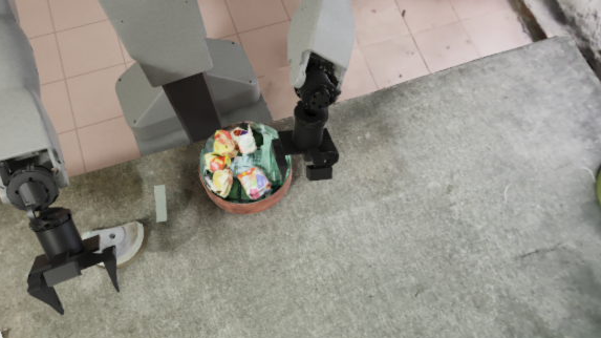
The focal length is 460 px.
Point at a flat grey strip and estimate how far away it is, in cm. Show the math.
Location: (161, 213)
Edge pixels: (159, 185), (162, 221)
Size in the image = √((162 − 159)² + (221 − 185)²) = 36 px
True size ≈ 9.3 cm
Depth = focal length × true size ÷ size in the image = 460 × 9.3 ÷ 36 = 118.8 cm
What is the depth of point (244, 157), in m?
1.150
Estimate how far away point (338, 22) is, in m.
0.800
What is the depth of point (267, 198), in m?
1.100
